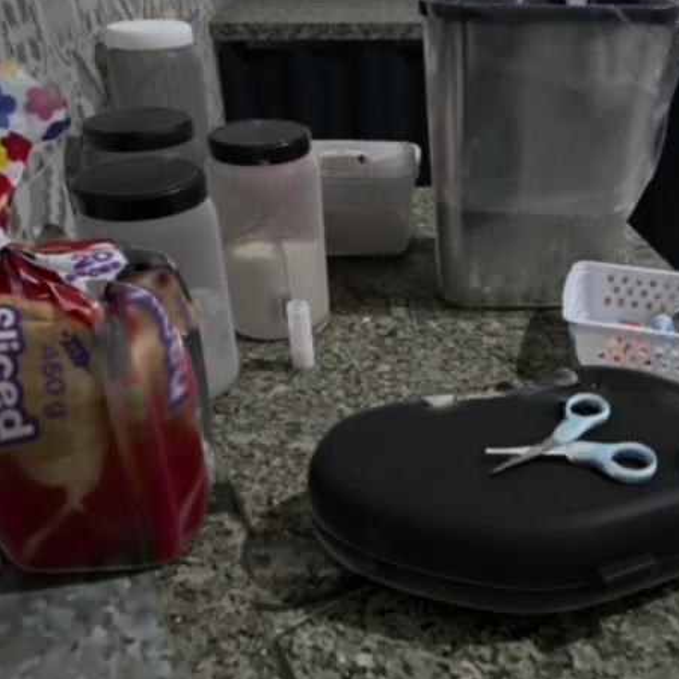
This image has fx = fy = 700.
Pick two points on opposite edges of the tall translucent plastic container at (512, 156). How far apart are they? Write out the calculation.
True size: about 22.8 cm
Edges: (430, 143), (666, 125)
Size in the image = sqrt((666 - 430)^2 + (143 - 125)^2) = 237 px
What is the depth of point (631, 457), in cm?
39.7
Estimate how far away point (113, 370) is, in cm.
34.1
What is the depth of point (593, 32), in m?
0.561
